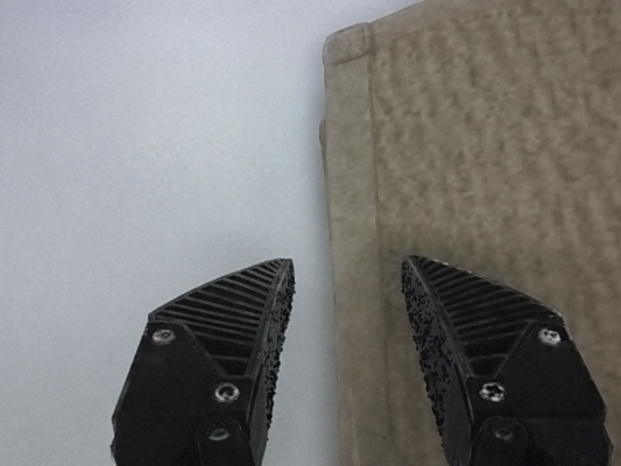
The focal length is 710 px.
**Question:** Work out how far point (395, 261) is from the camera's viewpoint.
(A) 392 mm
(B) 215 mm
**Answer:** B

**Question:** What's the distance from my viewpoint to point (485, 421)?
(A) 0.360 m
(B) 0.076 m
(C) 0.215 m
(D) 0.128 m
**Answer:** D

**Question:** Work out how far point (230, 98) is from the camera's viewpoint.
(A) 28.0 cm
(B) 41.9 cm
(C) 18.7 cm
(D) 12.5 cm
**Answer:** A

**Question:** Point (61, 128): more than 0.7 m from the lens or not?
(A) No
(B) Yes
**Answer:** A

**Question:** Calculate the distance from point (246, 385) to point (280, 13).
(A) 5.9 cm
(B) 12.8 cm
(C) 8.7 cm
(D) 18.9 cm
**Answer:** D

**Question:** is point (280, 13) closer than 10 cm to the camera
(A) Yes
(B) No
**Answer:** B

